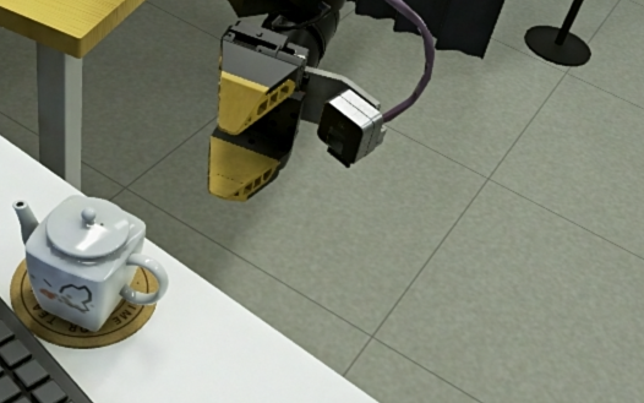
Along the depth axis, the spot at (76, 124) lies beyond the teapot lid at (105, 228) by fifty-five centimetres.
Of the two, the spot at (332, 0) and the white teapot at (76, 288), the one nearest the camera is the white teapot at (76, 288).
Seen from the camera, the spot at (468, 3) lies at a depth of two hundred twenty-eight centimetres.
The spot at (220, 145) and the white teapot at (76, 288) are twenty-one centimetres apart.
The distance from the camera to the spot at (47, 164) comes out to one hundred ten centimetres.
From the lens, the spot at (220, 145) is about sixty-nine centimetres away.
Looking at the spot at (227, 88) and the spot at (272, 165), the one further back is the spot at (272, 165).
